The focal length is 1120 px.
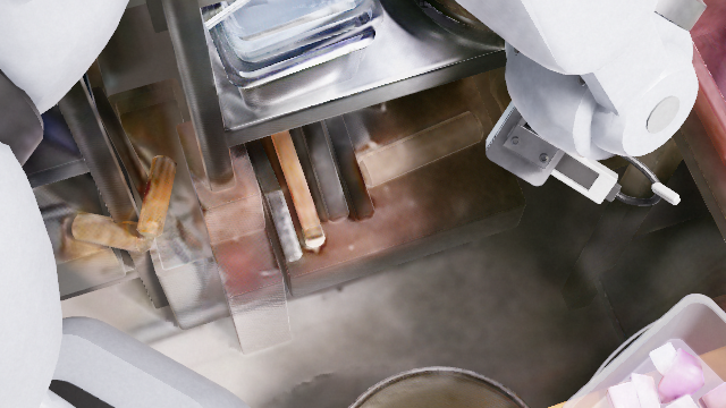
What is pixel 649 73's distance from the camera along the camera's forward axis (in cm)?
54.6

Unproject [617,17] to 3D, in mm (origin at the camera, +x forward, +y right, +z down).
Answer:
(495, 112, -82)

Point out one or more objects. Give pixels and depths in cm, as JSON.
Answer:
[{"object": "chopped onion", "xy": [678, 382], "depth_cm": 95.1}, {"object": "brown bar", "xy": [456, 134], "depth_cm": 154.6}]

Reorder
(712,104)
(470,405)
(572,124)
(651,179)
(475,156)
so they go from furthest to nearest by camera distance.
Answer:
1. (475,156)
2. (470,405)
3. (712,104)
4. (651,179)
5. (572,124)

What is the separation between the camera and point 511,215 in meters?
1.570

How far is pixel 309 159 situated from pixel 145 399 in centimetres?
39.8

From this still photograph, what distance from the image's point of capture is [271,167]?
1564 mm

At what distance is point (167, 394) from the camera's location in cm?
142.6

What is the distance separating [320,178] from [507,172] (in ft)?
0.867

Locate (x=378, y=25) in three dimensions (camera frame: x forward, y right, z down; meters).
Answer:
(1.223, 0.017, -0.194)

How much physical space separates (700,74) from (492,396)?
22.83 inches

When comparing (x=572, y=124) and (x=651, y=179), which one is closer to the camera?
(x=572, y=124)

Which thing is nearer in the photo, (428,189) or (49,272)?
(49,272)

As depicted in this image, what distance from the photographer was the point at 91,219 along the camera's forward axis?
1.468 metres

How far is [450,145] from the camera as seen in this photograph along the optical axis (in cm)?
154.8

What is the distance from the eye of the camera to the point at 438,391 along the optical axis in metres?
1.448

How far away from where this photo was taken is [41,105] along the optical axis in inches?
23.01

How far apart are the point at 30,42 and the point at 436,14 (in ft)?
2.708
